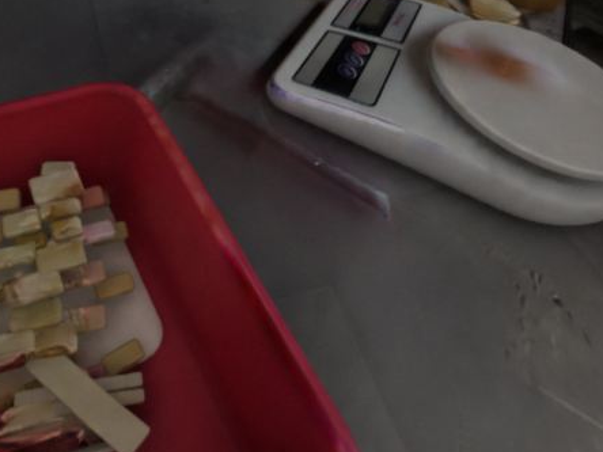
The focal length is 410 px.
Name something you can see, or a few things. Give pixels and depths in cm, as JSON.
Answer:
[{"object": "white digital kitchen scale", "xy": [440, 120], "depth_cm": 27.3}, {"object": "chopped food chunk", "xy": [14, 297], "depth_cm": 14.0}]

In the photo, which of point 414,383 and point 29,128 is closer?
point 29,128

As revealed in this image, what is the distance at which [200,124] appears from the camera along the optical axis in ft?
0.81

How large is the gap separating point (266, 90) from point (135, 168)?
0.12 metres

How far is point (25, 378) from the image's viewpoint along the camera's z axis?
0.477ft

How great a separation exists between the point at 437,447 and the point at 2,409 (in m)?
0.18

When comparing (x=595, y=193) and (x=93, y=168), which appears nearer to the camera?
(x=93, y=168)

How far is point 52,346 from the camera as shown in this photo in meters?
0.14

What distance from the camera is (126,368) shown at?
6.40 inches

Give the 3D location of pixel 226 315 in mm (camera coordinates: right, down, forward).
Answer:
(-30, 33, 154)

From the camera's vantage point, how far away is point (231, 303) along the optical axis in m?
0.15

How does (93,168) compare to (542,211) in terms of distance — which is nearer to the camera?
(93,168)

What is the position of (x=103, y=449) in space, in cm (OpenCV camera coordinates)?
(-6.9, 7.7, 13.9)

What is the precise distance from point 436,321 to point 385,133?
11.0 centimetres

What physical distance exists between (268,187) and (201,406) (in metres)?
0.12

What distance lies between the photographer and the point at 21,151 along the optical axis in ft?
0.51

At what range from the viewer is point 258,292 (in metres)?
0.14

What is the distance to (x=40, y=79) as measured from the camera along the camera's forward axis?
0.23 meters
